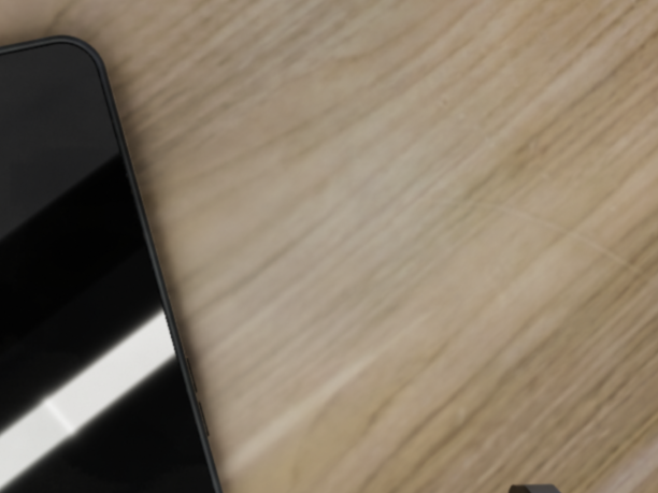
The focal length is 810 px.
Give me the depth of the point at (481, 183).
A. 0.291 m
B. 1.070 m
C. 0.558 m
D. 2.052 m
A. 0.291 m

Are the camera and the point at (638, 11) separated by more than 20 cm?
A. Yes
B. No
A. Yes

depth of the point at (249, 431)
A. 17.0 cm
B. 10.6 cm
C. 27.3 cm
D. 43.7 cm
C. 27.3 cm

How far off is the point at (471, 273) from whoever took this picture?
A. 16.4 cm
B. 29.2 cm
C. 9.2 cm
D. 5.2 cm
B. 29.2 cm

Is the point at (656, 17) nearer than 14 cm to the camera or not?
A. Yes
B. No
B. No

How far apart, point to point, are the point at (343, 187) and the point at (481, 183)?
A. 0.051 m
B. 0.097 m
A. 0.051 m

